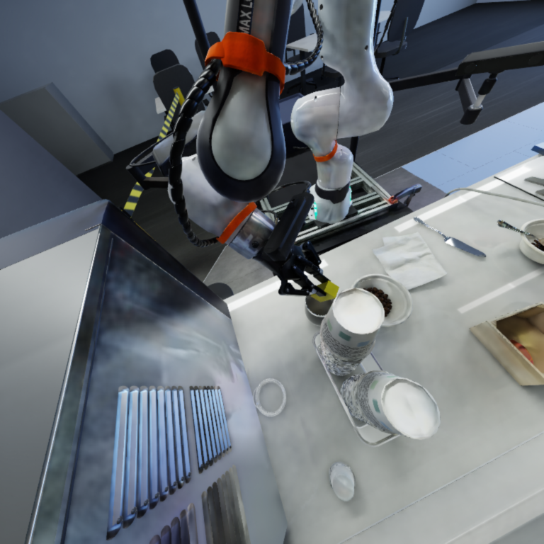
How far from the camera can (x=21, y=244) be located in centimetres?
27.0

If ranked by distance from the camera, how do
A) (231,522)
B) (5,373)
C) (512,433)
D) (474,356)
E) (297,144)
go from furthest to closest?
(297,144), (474,356), (512,433), (231,522), (5,373)

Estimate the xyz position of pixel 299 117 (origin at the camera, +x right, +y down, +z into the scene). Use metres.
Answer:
(0.072, -0.410, 0.496)

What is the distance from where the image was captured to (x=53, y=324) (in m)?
0.175

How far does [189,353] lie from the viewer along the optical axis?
31.2 centimetres

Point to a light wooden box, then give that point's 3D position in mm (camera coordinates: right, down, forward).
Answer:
(528, 332), at (616, 146, 449)

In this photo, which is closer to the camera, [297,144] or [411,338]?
[411,338]

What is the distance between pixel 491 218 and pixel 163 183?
1058 millimetres

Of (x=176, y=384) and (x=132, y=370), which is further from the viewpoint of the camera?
(x=176, y=384)

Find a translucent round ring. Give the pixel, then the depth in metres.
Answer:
(273, 388), 0.492 metres

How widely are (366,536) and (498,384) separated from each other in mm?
410

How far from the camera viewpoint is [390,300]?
53.5 cm

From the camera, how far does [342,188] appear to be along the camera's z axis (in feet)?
2.098

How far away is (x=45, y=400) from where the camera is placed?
5.41 inches

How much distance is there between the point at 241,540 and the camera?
242 millimetres

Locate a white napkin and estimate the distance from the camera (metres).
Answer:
(406, 261), 0.573 metres

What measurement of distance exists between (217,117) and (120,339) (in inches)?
9.97

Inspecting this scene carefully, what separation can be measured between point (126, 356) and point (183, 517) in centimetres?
16.7

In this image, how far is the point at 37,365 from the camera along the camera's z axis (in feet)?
0.507

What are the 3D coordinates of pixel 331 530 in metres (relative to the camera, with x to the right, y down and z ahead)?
(0.113, 0.497, 0.358)
